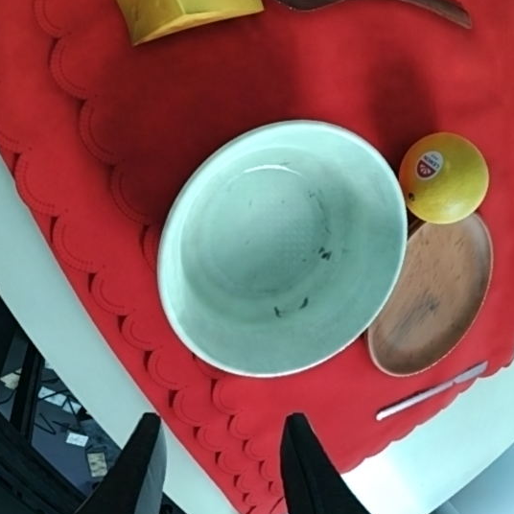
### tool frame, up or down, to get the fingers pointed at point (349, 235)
Move the gripper up.

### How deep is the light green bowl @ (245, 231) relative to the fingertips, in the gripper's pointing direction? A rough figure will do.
Roughly 4 inches ahead of the tips.

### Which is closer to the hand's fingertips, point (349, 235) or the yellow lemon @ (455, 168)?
That's point (349, 235).

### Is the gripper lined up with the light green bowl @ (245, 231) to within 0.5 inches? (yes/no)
no

